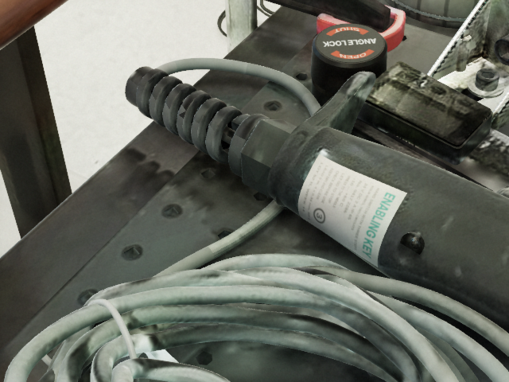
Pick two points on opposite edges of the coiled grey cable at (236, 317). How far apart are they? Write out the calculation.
Real span: about 13.1 cm
Edges: (62, 317), (486, 317)
Apparent span = 486 - 62 = 424 px
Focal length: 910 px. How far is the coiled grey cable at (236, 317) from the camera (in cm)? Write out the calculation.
Depth = focal length * real span / apparent span = 910 * 13.1 / 424 = 28.1 cm
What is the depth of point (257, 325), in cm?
28.3
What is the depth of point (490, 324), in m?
0.28
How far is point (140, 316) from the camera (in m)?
0.26
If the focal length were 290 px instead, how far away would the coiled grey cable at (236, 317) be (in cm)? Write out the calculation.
Depth = focal length * real span / apparent span = 290 * 13.1 / 424 = 9.0 cm
